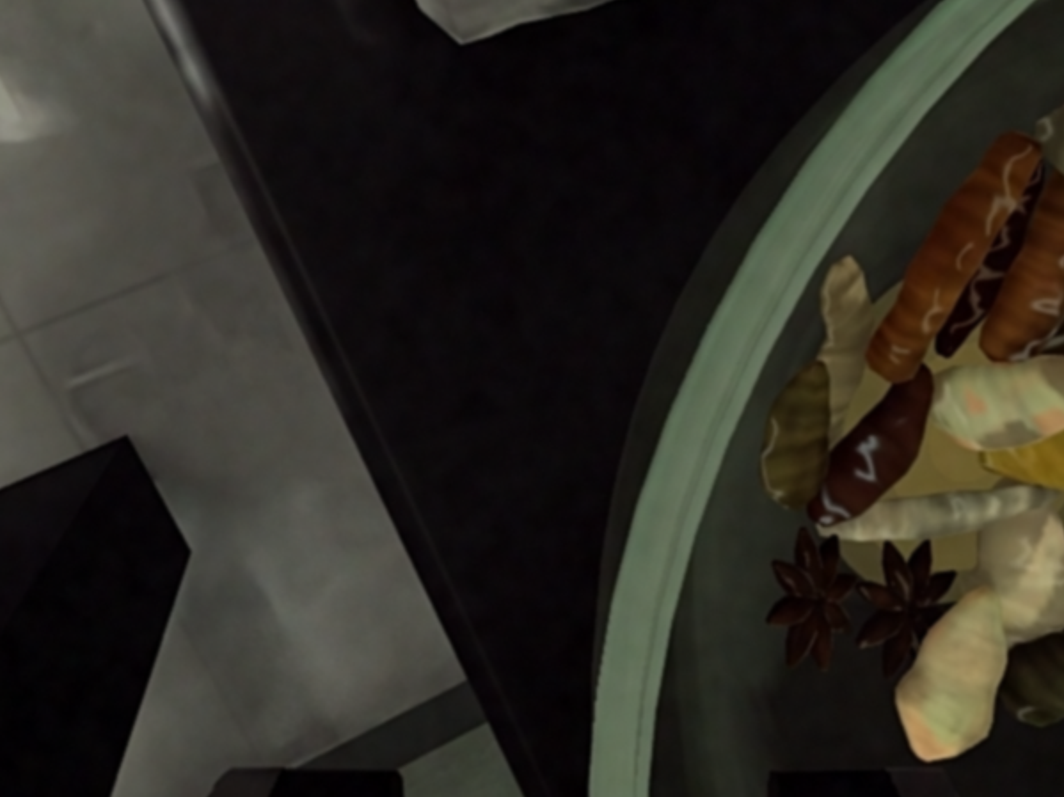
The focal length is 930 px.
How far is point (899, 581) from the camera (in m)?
0.184
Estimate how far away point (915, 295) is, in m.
0.165
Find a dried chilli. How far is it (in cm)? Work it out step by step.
Pixel: (855, 464)
Opposite edges: (813, 519), (934, 392)
Apparent size = √((934 - 813)² + (519 - 392)²) = 175 px
Physical size ≈ 3.3 cm
Depth = focal length × physical size / apparent size = 930 × 3.3 / 175 = 17.5 cm
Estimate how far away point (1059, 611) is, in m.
0.187
